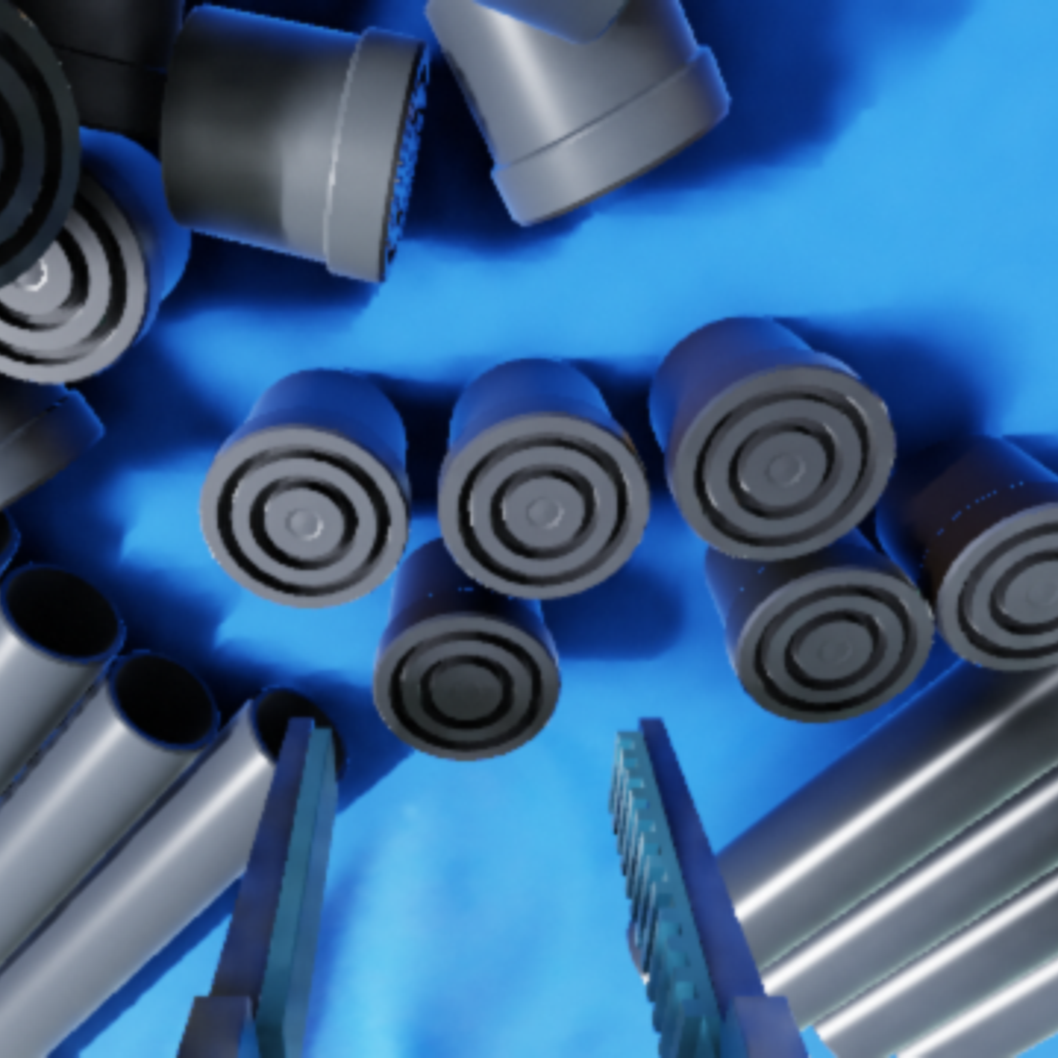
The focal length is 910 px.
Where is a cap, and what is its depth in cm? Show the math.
Location: (465, 668)
Edges: (388, 617), (548, 722)
Apparent size = √((548 - 388)² + (722 - 617)²) = 191 px
Actual size ≈ 3.4 cm
Depth = focal length · actual size / apparent size = 910 · 3.4 / 191 = 16.2 cm
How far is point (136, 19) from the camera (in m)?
0.113
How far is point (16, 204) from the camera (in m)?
0.101
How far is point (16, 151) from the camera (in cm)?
9.9
